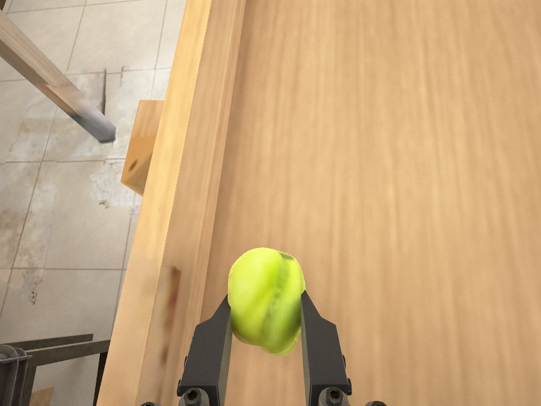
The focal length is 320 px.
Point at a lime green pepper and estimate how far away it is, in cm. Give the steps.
Location: (256, 321)
Edge pixels: (259, 348), (271, 248)
Apparent size = sqrt((271 - 259)**2 + (348 - 248)**2) = 101 px
Physical size ~ 4.5 cm
Distance = focal length * physical size / apparent size = 320 * 4.5 / 101 = 14.3 cm
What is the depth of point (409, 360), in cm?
19.5
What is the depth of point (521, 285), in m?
0.20
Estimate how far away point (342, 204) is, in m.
0.23
